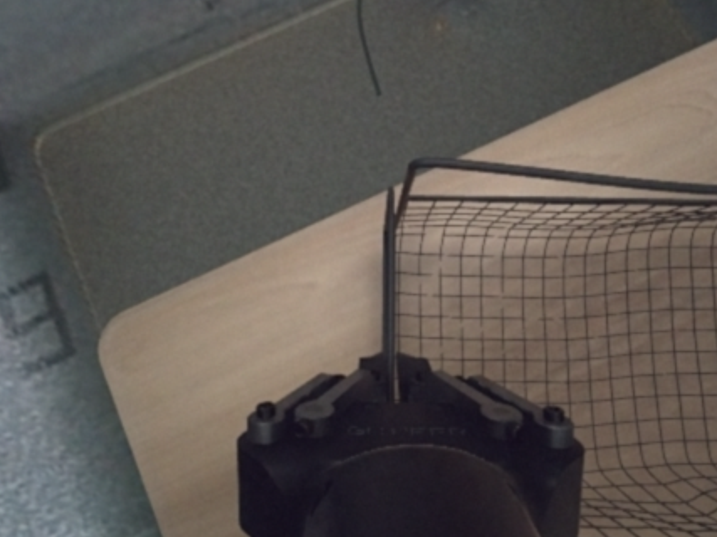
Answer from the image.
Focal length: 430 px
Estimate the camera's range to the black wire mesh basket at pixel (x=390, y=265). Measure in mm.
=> Estimated at 182 mm.
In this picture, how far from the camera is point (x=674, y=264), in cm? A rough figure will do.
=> Roughly 28 cm.
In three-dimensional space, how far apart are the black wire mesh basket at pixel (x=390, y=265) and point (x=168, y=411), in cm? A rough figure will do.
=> Straight line: 19 cm.
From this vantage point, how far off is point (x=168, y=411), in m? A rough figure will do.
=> Looks like 0.28 m.
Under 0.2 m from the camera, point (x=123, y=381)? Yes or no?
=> No.
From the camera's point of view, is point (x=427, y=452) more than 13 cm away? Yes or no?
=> No.
